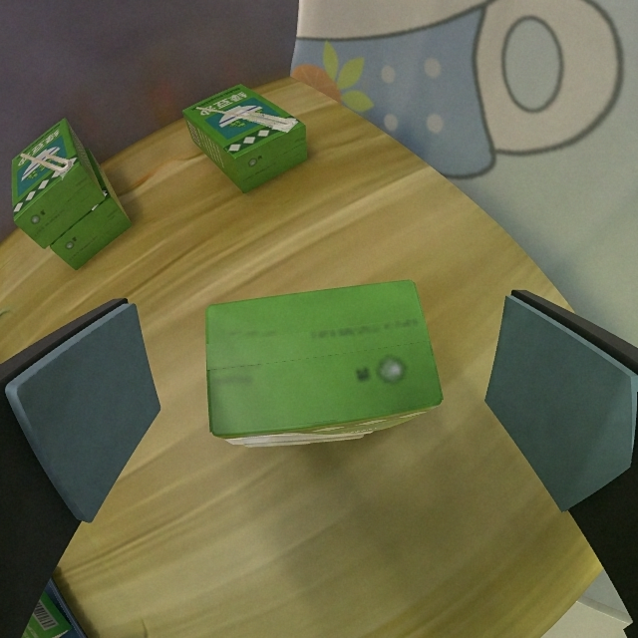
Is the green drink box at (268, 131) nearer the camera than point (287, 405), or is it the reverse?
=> Point (287, 405) sits closer.
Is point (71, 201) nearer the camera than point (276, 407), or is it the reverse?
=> I'd say point (276, 407).
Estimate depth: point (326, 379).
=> About 3.3 in from the camera.
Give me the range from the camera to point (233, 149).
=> It's roughly 8.2 in from the lens.
